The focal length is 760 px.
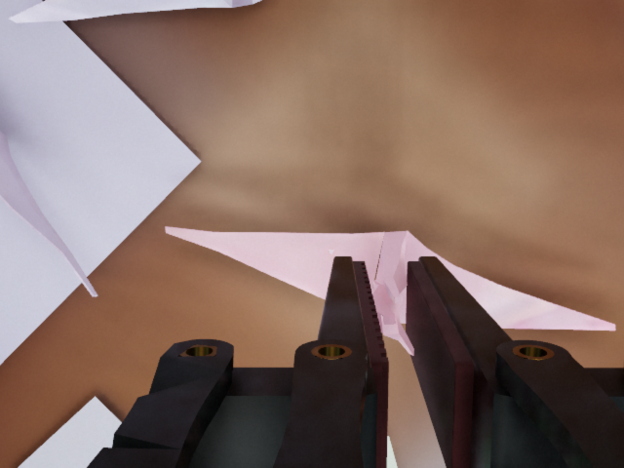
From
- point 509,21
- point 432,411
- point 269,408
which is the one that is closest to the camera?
point 269,408

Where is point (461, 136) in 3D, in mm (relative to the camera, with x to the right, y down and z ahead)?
(46, -30, 231)

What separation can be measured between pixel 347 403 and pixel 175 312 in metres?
0.168

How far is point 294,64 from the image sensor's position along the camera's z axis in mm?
231

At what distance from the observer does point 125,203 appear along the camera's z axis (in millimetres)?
244

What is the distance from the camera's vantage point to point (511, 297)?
222 mm

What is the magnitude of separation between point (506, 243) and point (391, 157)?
4.5 cm

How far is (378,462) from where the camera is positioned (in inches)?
4.95

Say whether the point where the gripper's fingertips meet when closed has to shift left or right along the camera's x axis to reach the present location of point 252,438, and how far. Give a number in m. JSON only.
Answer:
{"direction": "left", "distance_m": 0.027}

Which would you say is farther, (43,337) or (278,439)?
(43,337)

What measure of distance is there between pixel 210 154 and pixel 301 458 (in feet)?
0.556

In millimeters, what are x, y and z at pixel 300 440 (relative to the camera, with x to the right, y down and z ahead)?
(-1, 23, 85)

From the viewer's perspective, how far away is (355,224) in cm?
24.1

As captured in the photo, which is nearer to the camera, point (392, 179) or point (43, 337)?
point (392, 179)

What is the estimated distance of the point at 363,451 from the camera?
4.30 inches

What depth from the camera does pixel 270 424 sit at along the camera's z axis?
0.108 metres

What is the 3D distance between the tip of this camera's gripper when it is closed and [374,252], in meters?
0.033

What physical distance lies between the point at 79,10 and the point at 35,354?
0.385 feet

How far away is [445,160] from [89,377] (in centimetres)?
14.2

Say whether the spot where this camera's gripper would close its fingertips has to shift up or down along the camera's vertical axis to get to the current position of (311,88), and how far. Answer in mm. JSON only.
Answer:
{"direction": "up", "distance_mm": 62}

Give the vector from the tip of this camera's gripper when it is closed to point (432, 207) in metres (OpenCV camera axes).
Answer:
(0.019, -0.026, 0.047)

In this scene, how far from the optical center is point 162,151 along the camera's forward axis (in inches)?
9.39

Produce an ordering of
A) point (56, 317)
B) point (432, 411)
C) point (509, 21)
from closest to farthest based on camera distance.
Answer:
1. point (432, 411)
2. point (509, 21)
3. point (56, 317)

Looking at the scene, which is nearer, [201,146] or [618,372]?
[618,372]

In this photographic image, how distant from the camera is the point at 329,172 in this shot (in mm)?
238

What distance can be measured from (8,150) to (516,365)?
7.31 inches

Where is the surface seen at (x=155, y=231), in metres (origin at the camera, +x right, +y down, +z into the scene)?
(-0.051, -0.001, 0.248)
